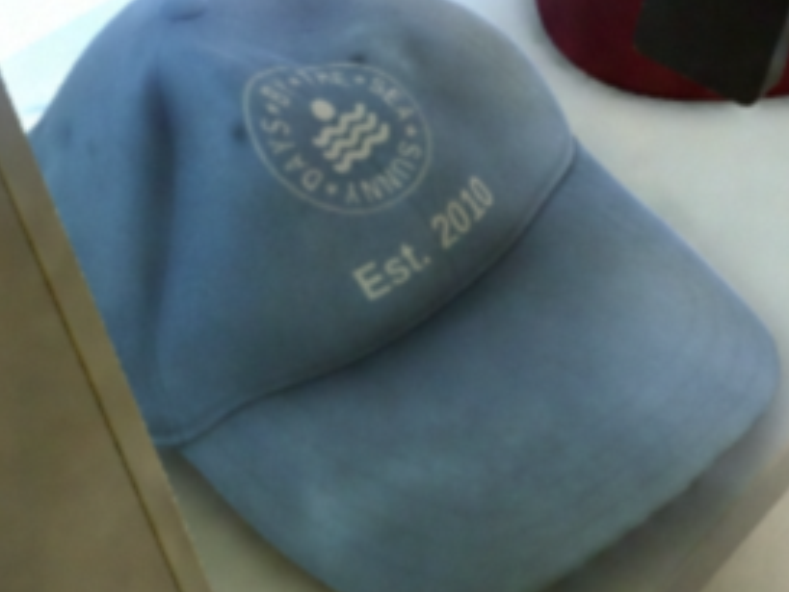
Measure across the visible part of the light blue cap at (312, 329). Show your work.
True size ~ 15.8 cm
Edges: (176, 450), (562, 109)
Size in the image = sqrt((562 - 176)**2 + (450 - 109)**2) = 515 px
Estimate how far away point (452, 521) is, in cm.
39.7
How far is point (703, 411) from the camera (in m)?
0.416
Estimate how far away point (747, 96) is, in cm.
23.1
